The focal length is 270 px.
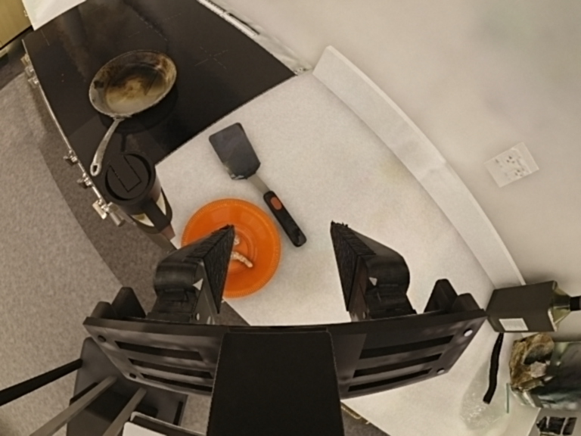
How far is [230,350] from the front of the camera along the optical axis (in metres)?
0.060

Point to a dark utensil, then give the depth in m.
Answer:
[234,151], 0.509 m

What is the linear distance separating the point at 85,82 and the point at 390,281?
2.448 ft

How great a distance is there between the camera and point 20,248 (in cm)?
96.0

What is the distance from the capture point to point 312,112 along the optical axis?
61.3 centimetres

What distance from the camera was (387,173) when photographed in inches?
24.70

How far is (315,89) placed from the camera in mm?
639

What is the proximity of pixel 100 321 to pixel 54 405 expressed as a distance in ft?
5.643

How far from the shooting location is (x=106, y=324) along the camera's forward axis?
7.3 cm

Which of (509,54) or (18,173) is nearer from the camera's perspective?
(509,54)

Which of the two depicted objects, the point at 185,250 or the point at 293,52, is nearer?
the point at 185,250

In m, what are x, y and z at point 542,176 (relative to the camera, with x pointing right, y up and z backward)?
(0.534, 0.087, -0.387)

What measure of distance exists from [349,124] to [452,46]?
321mm

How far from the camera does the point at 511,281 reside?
0.591 m

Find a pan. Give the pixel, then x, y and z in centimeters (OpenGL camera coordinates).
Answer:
[124, 87], at (-38.5, 30.3, -49.0)

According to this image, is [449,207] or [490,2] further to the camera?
[449,207]

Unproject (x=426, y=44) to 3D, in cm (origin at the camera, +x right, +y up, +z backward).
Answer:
(27.1, 34.6, -41.0)

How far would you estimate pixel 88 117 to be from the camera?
0.451 meters

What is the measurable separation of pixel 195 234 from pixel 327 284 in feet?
0.870

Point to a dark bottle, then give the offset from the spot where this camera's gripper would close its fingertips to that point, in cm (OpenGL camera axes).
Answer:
[542,312], offset (62.3, -22.7, -24.0)
